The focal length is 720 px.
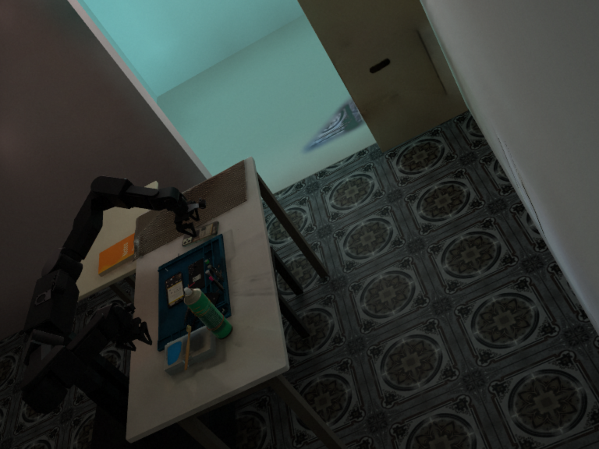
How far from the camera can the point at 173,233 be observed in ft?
9.736

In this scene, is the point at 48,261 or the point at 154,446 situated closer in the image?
the point at 48,261

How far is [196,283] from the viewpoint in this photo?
2.649 meters

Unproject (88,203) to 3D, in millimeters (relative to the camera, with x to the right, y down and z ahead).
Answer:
(-828, -81, 2811)

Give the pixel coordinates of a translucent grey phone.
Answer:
(208,229)

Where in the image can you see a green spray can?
(214, 323)

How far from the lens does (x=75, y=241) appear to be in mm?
2726

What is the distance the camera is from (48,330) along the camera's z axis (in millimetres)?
2446

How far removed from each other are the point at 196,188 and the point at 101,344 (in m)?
1.097

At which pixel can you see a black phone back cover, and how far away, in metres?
[198,277], 2.664 metres

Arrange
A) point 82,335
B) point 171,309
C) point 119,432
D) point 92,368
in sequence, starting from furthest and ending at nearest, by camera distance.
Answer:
point 119,432 > point 92,368 > point 171,309 > point 82,335

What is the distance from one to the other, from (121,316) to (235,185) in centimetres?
91.8

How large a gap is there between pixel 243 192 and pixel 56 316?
0.879 meters

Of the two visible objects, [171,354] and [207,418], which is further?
[207,418]

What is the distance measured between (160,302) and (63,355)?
2.060 ft

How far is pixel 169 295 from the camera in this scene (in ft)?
8.767

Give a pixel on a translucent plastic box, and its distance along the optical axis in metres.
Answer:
[203, 346], 2.345 metres

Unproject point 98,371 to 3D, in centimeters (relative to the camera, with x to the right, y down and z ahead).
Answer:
(-79.5, 58.2, 283.6)

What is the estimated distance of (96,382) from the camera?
273.9cm

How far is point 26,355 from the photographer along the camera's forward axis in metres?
2.335

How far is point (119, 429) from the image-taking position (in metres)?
3.077
